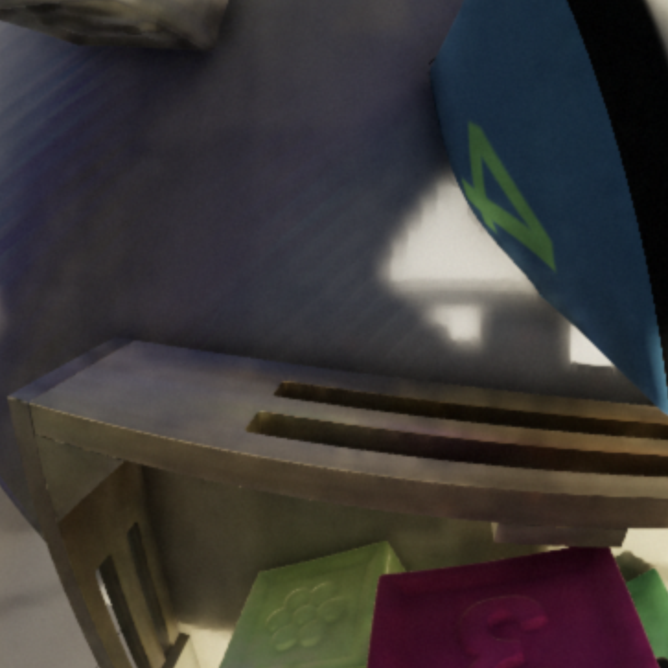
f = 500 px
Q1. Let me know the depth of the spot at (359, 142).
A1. roughly 129 millimeters

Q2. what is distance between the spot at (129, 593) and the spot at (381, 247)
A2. roughly 149 millimeters

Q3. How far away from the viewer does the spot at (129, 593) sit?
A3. roughly 158 millimeters

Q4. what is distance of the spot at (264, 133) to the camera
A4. roughly 134 millimeters

